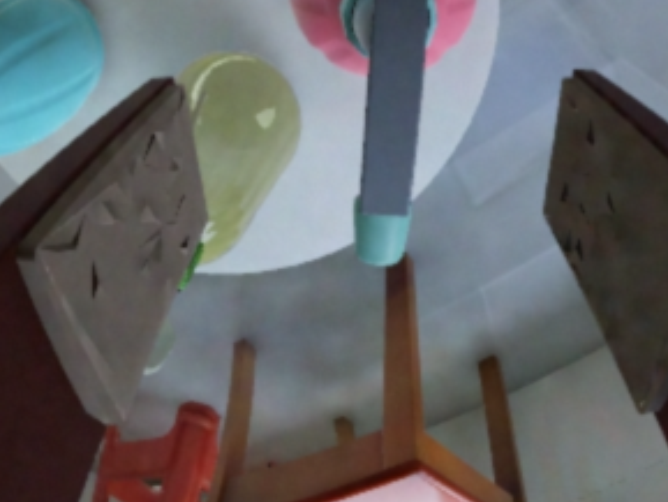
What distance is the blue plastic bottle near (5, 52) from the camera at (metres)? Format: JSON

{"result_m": 0.206}

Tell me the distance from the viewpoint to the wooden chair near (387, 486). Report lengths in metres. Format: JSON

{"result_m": 0.580}

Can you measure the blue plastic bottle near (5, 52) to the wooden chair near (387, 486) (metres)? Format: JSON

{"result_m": 0.579}

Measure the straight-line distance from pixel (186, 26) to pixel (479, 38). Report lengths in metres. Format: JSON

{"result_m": 0.179}

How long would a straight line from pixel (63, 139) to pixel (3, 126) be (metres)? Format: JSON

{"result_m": 0.122}

